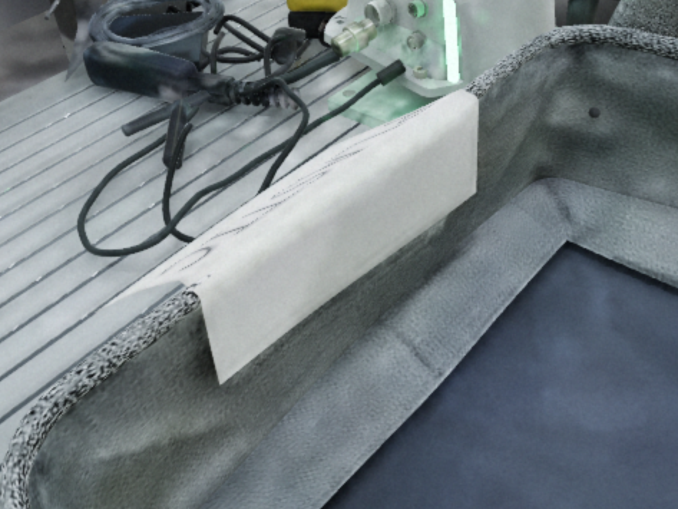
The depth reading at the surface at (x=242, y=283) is 215 mm.
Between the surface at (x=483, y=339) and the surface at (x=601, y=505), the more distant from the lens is the surface at (x=483, y=339).
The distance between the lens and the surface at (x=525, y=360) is 292 mm.
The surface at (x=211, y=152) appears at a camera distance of 677 mm.
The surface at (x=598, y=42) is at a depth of 312 mm.
